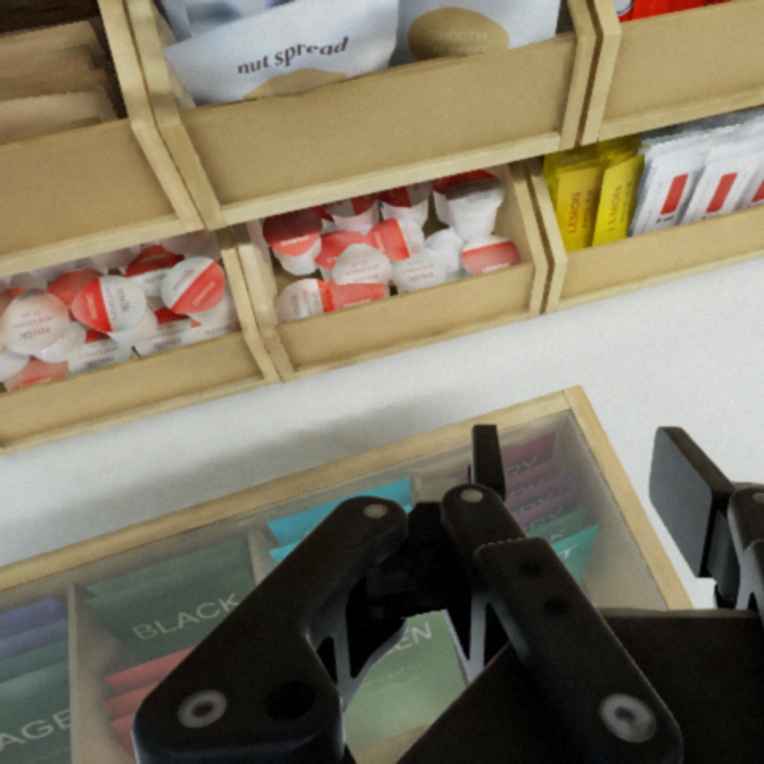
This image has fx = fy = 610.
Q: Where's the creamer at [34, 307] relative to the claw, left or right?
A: Left.
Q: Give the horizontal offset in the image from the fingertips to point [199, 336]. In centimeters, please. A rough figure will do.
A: Left by 17 centimetres.
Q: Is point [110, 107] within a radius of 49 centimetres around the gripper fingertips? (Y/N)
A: Y.
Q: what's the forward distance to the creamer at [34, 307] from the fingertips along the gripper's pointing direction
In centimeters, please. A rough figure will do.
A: 16 centimetres.
